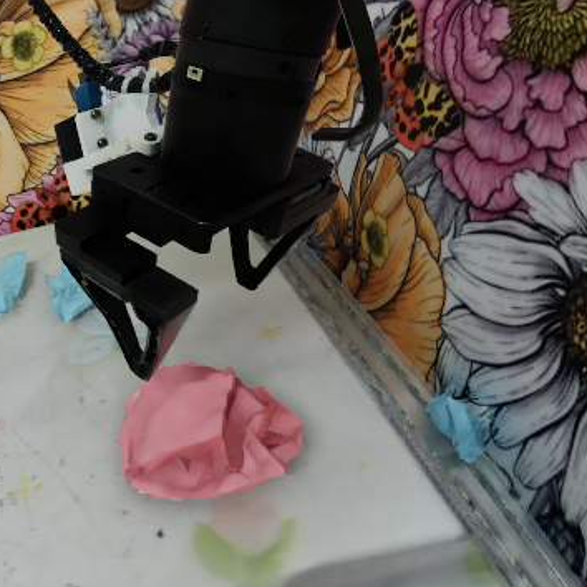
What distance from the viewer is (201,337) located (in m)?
0.356

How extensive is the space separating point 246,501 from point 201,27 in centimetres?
23.4

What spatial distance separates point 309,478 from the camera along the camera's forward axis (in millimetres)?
250

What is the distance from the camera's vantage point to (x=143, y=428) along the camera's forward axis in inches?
9.86

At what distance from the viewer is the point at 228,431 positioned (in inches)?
9.57

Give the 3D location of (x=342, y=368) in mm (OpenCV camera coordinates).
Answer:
(38, 59, 339)

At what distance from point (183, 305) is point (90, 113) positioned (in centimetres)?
12.8

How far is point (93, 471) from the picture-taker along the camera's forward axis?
238 millimetres

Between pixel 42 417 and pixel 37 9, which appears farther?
pixel 42 417

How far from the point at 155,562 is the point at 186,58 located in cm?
23.3

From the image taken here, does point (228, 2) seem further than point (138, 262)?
No

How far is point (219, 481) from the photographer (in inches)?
8.77

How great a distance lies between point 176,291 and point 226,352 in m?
0.190

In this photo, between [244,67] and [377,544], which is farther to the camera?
[377,544]

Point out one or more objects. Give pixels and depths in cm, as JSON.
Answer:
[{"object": "large pink paper scrap", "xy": [163, 455], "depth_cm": 22.6}, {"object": "light blue paper scrap", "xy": [451, 413], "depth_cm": 32.7}]

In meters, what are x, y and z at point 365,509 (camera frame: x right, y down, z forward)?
(0.042, 0.126, 0.233)

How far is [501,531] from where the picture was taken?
0.890 feet

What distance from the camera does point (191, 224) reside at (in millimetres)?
148
